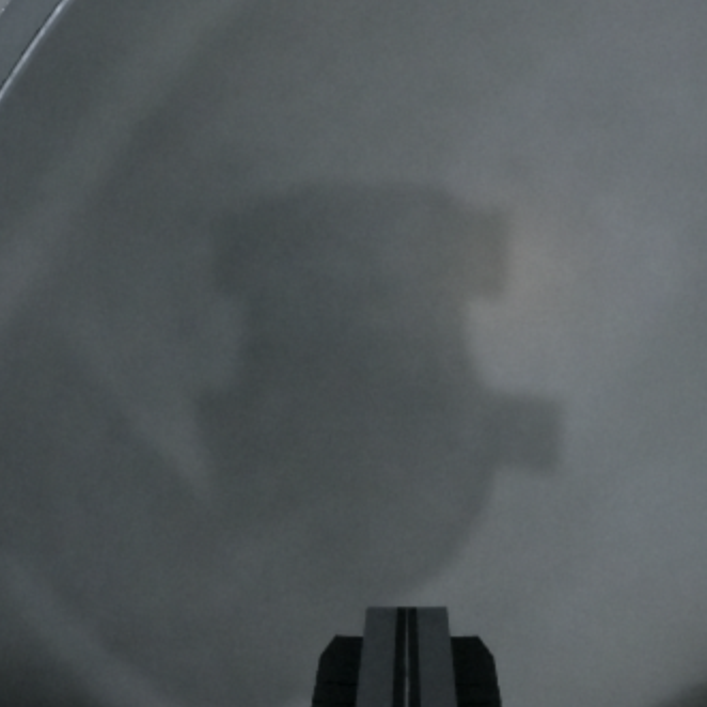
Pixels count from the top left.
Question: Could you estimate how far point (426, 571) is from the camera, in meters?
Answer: 0.227 meters

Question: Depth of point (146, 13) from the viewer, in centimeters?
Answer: 19.6 centimeters

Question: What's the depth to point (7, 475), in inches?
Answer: 9.8 inches

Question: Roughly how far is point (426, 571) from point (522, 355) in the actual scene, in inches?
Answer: 3.6 inches

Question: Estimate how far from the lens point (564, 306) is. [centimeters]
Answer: 19.8 centimeters

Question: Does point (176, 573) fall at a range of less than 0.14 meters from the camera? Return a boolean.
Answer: false

